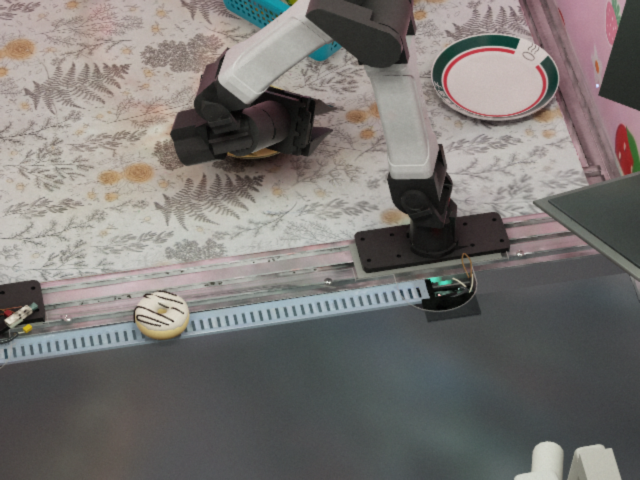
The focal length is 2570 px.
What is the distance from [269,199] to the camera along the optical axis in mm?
3479

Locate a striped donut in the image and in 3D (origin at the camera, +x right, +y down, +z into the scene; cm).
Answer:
(164, 321), at (-19.8, 10.4, 326.7)

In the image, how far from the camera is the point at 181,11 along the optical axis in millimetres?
3755

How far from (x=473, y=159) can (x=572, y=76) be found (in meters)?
0.290

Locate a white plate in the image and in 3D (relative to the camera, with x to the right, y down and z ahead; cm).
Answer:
(503, 61), at (26.2, -25.5, 366.8)

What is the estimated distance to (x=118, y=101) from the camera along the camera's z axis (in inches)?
142.46

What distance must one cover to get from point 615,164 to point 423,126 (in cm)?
45.5

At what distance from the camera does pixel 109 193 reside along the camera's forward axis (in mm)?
3489

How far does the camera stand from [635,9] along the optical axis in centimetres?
283.8

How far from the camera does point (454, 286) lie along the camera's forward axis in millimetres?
3389

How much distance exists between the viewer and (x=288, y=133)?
339.4cm

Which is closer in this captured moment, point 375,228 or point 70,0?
point 375,228

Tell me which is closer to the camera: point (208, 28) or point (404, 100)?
point (404, 100)

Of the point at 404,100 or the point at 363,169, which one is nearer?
the point at 404,100

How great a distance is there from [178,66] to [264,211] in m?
0.321

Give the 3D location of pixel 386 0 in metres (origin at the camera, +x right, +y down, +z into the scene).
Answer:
(0.081, -0.293, 3.139)

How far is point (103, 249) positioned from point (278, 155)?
293 millimetres

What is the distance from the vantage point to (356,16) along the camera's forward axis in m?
3.104

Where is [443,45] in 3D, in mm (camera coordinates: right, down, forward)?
(178, -280, 3700)
